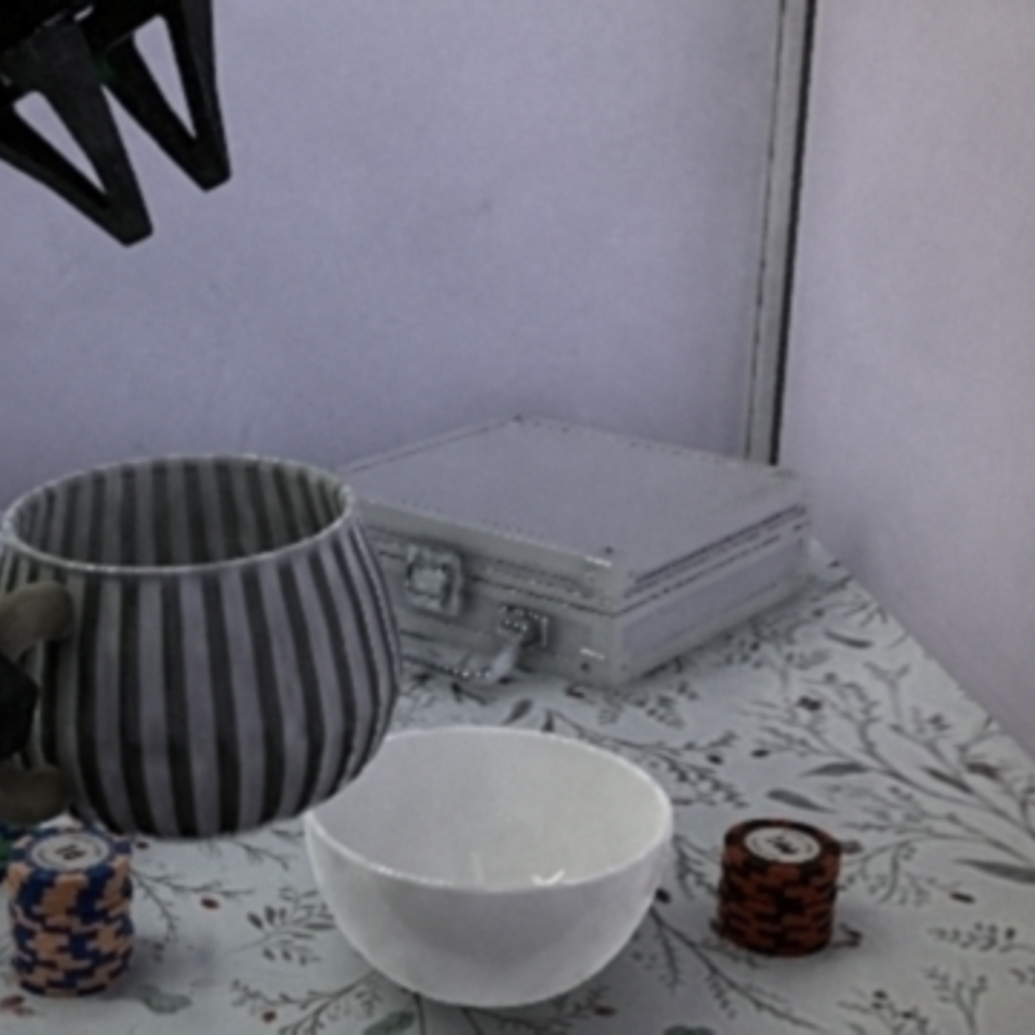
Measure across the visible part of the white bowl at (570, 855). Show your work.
True size ≈ 11.2 cm
Edges: (310, 865), (664, 865)
Size in pixels = 664 - 310 = 354 px
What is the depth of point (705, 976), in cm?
62.2
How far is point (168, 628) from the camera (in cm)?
40.9
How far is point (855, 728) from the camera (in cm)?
82.0
